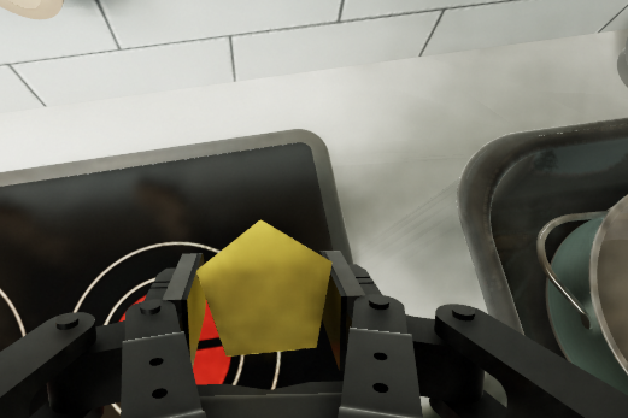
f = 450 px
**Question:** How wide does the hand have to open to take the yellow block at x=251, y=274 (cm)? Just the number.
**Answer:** 3.6

